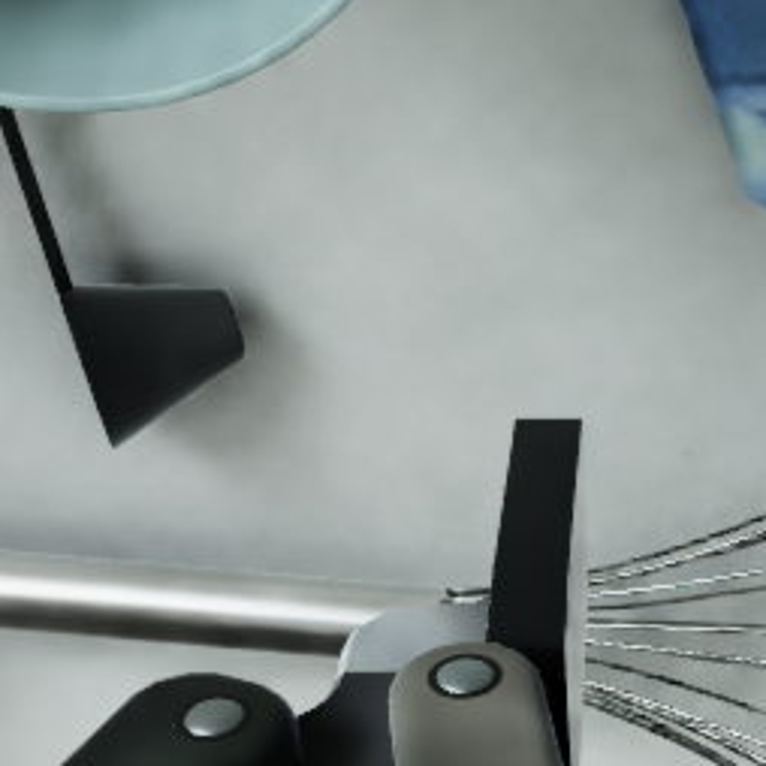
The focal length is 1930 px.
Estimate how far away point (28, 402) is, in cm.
38.0
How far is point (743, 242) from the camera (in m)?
0.374
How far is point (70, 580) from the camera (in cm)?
38.0
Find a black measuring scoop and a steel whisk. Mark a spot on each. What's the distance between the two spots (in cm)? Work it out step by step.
Black measuring scoop: pixel (176, 348), depth ≈ 35.3 cm
Steel whisk: pixel (64, 604), depth ≈ 37.9 cm
Gap in the image plane ≈ 5.7 cm
Depth gap = 37.9 - 35.3 = 2.6 cm
Total distance = √(gap in the image plane² + depth gap²) = √(5.7² + 2.6²) = 6.3 cm
